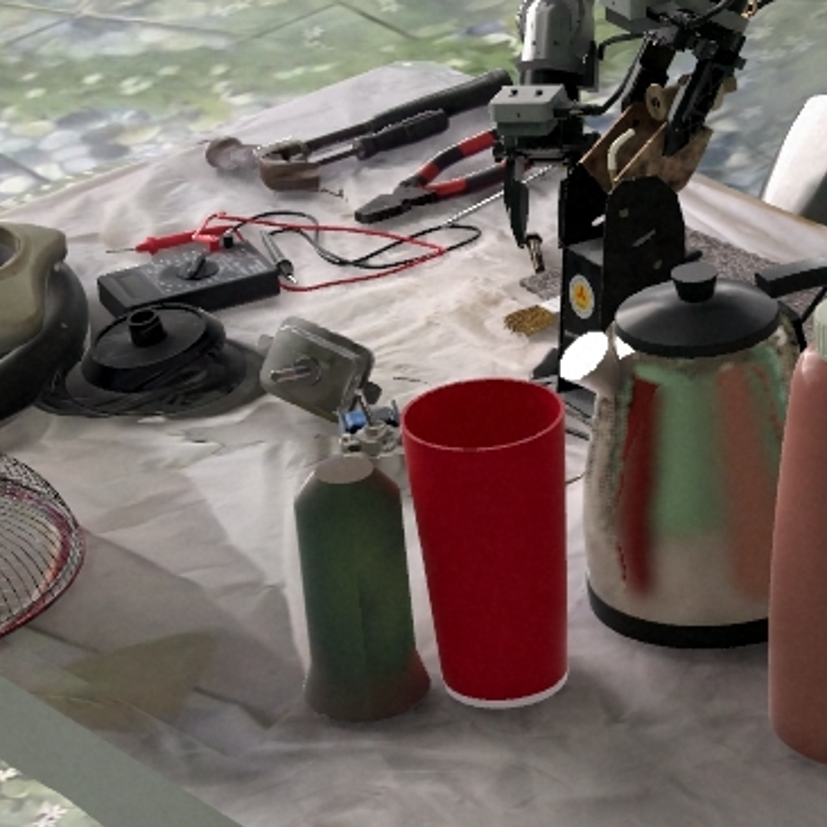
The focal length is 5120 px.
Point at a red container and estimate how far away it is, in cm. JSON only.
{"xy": [511, 572], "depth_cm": 338.9}
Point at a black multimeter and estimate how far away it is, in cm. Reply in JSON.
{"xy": [229, 285], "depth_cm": 405.3}
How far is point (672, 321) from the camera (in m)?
3.429
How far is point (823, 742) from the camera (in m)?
3.324
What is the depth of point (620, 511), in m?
3.466
